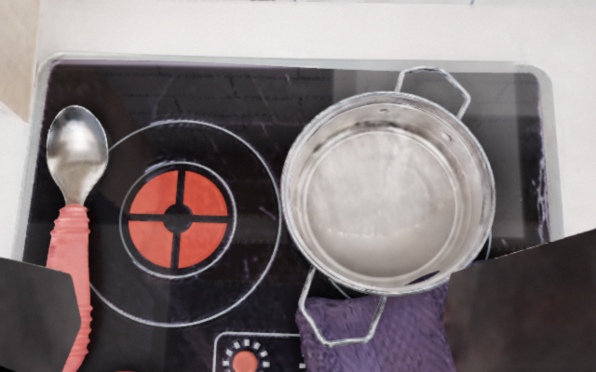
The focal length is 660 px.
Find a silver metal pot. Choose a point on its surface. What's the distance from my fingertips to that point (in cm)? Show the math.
Where the fingertips would meet: pixel (261, 295), depth: about 11.7 cm
Silver metal pot: pixel (359, 160), depth: about 34.2 cm
Ahead = object depth - fingertip depth = 34.2 - 11.7 = 22.5 cm
Right of the fingertips: about 3.9 cm
Down from the fingertips: about -3.3 cm
Total distance = sqrt(ahead^2 + right^2 + down^2) = sqrt(22.5^2 + 3.9^2 + (-3.3)^2) = 23.1 cm
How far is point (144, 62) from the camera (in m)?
0.361
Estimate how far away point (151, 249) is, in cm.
33.3
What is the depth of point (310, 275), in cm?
30.1
